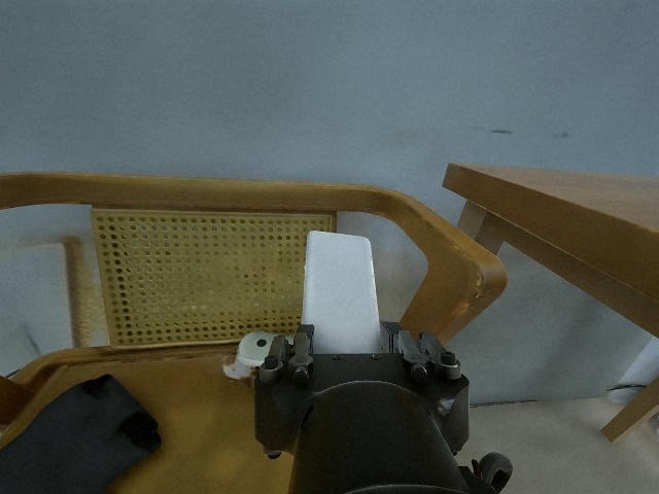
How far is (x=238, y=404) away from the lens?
34.3 cm

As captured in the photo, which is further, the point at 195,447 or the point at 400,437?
the point at 195,447

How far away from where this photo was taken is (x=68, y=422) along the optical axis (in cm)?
28.5

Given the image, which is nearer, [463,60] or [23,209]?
[463,60]

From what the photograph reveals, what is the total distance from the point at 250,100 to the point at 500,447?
3.404 ft

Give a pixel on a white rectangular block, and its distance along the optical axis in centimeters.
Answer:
(348, 324), 19.5 centimeters

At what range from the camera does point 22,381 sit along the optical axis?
1.119ft

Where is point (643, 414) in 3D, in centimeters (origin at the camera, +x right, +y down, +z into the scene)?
(83.9, 44.8, 69.5)

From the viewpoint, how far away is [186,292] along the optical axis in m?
0.392

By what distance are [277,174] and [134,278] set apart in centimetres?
26.2

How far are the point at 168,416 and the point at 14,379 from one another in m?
0.217

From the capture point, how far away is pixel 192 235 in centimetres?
37.8

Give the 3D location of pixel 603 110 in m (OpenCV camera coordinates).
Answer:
(0.468, -0.233, 0.443)

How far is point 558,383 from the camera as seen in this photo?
2.704 feet

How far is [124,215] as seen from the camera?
1.169 feet

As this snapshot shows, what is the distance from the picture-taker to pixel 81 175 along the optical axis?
12.99 inches

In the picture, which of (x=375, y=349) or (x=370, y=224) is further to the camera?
(x=370, y=224)

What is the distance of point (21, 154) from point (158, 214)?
0.231 metres
